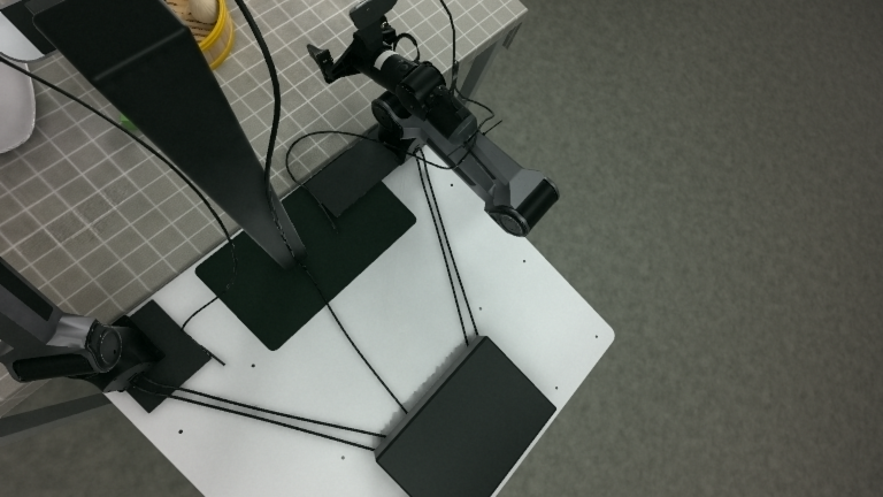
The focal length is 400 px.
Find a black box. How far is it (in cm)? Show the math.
Location: (460, 410)
Endpoints: (424, 394), (510, 471)
Span in pixels = √((510 − 424)² + (471 − 394)²) = 115 px
Physical span ≈ 19.7 cm
Depth = focal length × physical span ÷ span in pixels = 400 × 19.7 ÷ 115 = 68.5 cm
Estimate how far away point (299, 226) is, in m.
0.73
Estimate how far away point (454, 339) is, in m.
0.76
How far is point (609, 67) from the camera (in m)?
1.95
